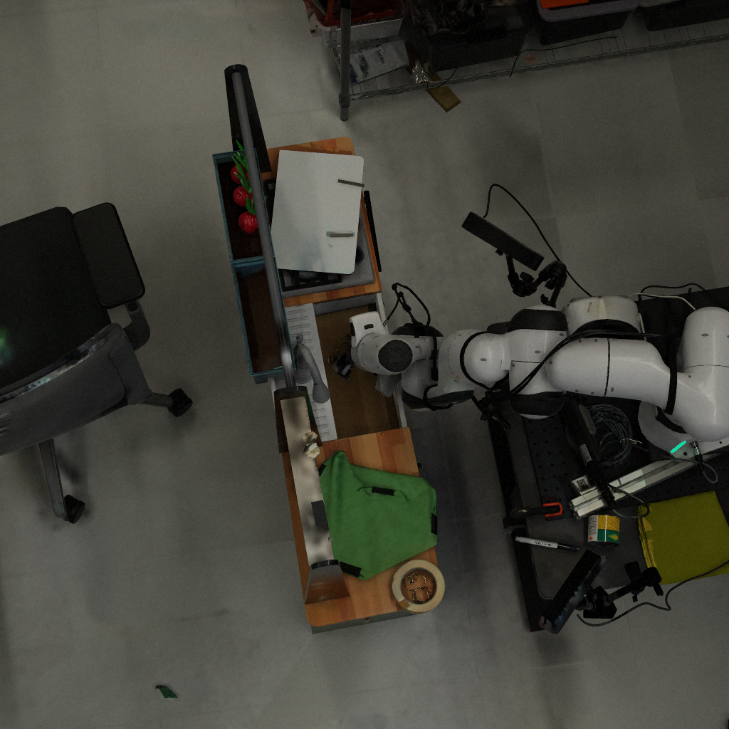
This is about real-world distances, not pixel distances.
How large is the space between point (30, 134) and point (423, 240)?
1132mm

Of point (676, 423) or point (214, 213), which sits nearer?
point (676, 423)

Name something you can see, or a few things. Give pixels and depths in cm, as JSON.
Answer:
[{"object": "white panel", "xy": [324, 235], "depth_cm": 337.9}, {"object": "beige masking tape roll", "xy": [441, 590], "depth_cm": 317.1}, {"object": "grey faucet spout", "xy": [302, 360], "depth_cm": 320.1}]

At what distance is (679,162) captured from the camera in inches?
162.35

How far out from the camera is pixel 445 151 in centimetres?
412.2

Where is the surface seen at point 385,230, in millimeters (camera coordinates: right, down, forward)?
(57, -367, 4052)

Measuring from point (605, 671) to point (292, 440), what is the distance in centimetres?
133.4

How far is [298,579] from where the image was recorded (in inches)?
148.59

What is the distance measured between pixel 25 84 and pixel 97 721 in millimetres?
1765

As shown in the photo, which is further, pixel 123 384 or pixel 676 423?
pixel 123 384

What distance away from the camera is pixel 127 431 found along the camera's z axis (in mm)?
3878

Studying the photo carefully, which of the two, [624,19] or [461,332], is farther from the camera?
[624,19]

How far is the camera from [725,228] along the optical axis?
13.349 ft

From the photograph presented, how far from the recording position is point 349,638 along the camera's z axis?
373.3cm

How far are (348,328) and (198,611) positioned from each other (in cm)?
85.5

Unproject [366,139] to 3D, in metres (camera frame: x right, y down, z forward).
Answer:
(0.007, -0.628, 4.129)

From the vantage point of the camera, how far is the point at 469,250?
403.9 cm

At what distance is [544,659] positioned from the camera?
12.224ft
